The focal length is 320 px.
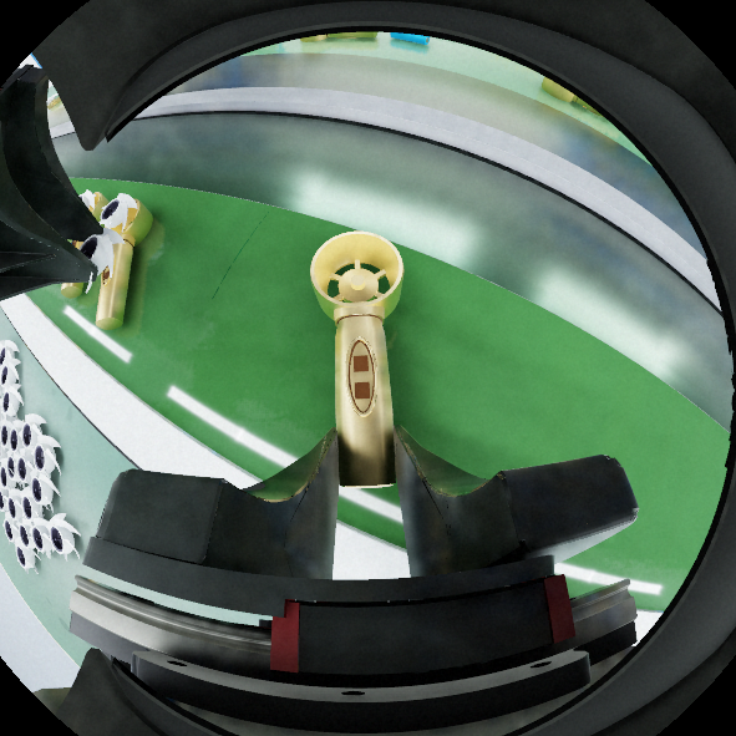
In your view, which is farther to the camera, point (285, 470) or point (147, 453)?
point (147, 453)

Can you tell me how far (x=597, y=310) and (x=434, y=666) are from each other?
0.248 m

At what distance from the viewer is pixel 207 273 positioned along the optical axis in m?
0.213

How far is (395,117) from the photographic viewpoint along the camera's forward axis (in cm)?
22.3

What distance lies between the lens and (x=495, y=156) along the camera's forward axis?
0.717 ft

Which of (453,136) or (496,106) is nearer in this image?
(453,136)

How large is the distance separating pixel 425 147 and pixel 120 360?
1.023 feet

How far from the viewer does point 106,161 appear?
273 mm

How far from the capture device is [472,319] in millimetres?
195

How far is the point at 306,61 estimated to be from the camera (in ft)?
0.952

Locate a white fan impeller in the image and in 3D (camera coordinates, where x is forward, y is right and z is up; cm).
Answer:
(97, 255), at (13.3, -15.9, 6.7)

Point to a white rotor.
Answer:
[45,465]

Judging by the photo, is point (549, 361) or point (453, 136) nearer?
point (549, 361)

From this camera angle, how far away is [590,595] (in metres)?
0.026

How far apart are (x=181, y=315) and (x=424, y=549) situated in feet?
0.716

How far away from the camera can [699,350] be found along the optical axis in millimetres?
181

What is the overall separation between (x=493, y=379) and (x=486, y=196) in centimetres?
14.8

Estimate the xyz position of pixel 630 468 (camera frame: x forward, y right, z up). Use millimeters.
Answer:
(166, 188, -71)

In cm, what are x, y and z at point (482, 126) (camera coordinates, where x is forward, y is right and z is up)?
(21.7, 10.3, 21.7)
